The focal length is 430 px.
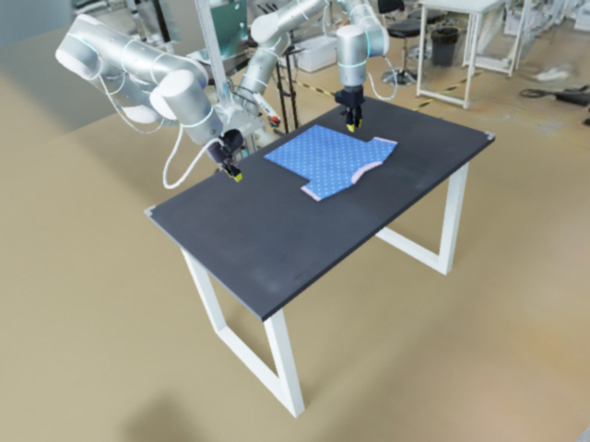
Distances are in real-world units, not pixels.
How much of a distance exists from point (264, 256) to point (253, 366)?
0.728 meters

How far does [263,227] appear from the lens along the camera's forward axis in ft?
4.673

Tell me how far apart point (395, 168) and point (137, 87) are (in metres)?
1.004

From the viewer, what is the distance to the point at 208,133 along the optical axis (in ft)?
3.881

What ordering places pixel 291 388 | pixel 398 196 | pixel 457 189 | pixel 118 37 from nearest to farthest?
pixel 118 37, pixel 398 196, pixel 291 388, pixel 457 189

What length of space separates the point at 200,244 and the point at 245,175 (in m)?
0.389

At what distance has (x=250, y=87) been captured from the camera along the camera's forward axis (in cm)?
203.7

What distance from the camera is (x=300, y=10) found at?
1.880 m

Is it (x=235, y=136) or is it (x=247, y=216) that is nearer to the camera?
(x=235, y=136)

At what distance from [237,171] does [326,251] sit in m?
0.369

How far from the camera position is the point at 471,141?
166.1 centimetres

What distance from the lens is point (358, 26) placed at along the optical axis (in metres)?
1.475

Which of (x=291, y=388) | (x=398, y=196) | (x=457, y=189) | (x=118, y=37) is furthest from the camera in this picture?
(x=457, y=189)

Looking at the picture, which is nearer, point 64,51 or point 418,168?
point 64,51

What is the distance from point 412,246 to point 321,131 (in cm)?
82.4

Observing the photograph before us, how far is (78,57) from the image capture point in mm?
1314

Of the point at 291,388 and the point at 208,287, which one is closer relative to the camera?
the point at 291,388

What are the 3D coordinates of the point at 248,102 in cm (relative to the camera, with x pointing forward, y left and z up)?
(204.2, 22.0, 55.9)

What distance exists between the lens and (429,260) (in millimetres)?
2179

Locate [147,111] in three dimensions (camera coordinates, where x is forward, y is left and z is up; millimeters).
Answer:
(1682, 575, 425)

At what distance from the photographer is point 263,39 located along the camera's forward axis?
195.6 centimetres

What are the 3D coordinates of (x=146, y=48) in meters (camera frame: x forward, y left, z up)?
(1.251, 0.430, 0.500)

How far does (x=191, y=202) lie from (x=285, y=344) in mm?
612
